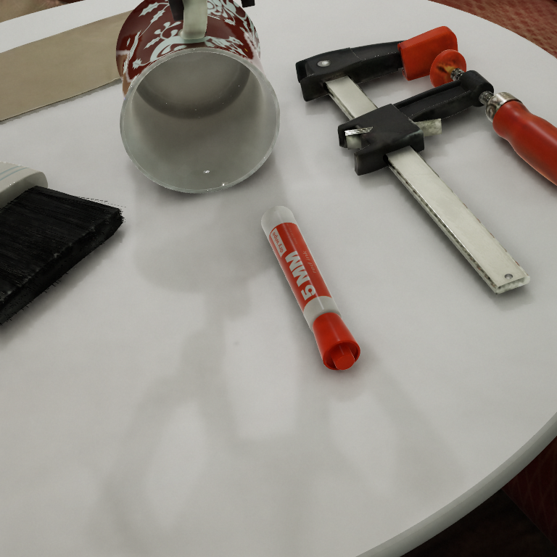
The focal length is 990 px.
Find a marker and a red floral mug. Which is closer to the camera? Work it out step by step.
Marker: at (316, 296), depth ~ 47.7 cm
Red floral mug: at (183, 83), depth ~ 63.7 cm
Compare the depths: 47.7 < 63.7
Closer: marker
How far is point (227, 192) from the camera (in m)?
0.59
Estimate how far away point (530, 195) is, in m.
0.55
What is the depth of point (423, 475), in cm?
41.0
